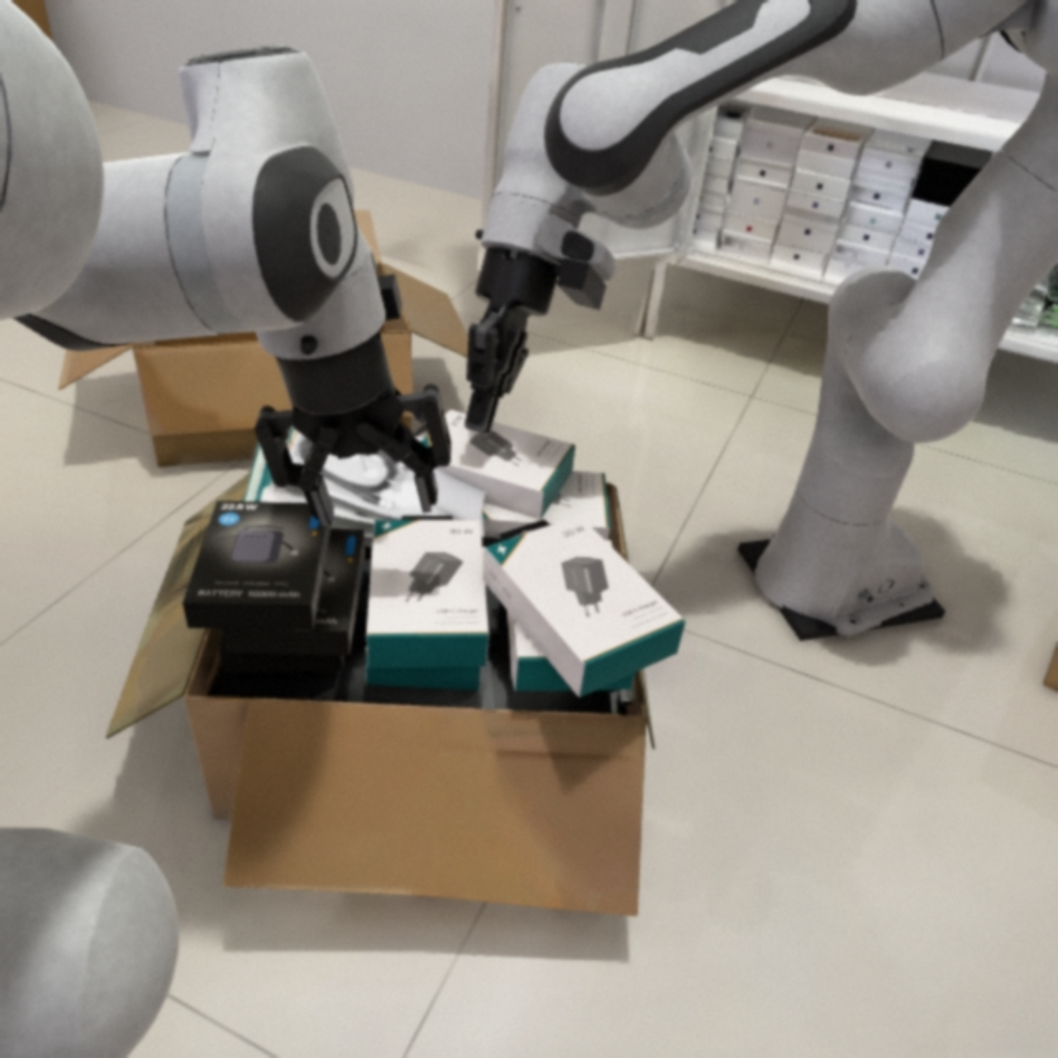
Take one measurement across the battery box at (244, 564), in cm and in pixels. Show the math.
Actual size ~ 10.2 cm
Opposite edges: (195, 563), (323, 567)
Size in the image = sqrt((323 - 195)**2 + (567 - 563)**2) = 128 px
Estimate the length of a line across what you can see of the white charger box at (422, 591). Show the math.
Actual size ~ 9.7 cm
Opposite edges: (370, 591), (485, 591)
Size in the image = 485 - 370 = 115 px
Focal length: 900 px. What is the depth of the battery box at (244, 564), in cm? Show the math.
Depth = focal length * actual size / size in the image = 900 * 10.2 / 128 = 71.7 cm
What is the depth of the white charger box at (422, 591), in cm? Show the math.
Depth = focal length * actual size / size in the image = 900 * 9.7 / 115 = 75.9 cm
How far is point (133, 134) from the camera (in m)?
2.321
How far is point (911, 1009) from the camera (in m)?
0.753
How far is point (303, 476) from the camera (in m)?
0.691
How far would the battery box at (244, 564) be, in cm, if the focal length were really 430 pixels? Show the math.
Depth = focal length * actual size / size in the image = 430 * 10.2 / 128 = 34.3 cm
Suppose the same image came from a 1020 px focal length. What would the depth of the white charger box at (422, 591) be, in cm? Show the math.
Depth = focal length * actual size / size in the image = 1020 * 9.7 / 115 = 86.0 cm
